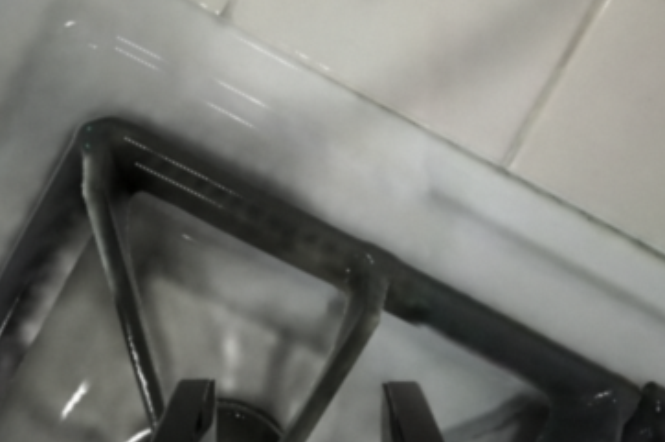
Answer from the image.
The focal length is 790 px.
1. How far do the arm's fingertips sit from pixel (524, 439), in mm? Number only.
214
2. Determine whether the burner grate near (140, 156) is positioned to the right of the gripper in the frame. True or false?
false
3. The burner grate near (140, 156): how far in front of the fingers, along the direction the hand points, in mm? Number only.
133
